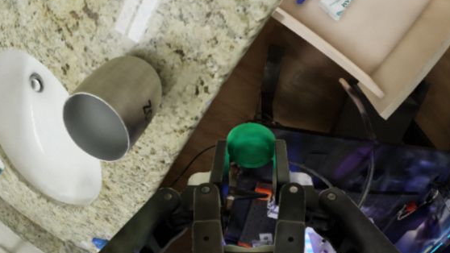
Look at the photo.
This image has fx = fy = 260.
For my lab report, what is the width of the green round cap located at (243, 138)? It measures about 2.9 cm.
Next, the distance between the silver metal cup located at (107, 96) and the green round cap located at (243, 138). Around 12.9 cm.
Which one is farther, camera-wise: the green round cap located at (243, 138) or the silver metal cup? The silver metal cup is further.
